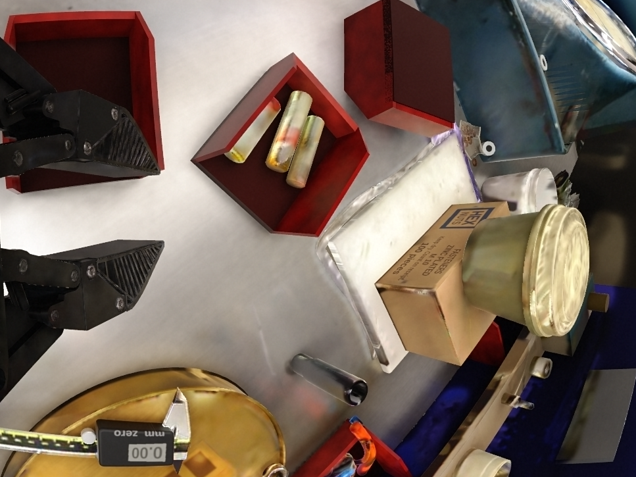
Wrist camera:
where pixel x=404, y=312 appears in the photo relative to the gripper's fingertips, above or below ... below
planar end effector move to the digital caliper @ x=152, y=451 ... left 1.1 in, then down 7.1 in
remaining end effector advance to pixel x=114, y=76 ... 3.5 in
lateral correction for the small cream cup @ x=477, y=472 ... right 10.7 in
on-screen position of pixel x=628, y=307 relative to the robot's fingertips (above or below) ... below
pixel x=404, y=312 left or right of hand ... right
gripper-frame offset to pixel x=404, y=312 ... right 7.1 in, then down 4.4 in, then forward 9.3 in
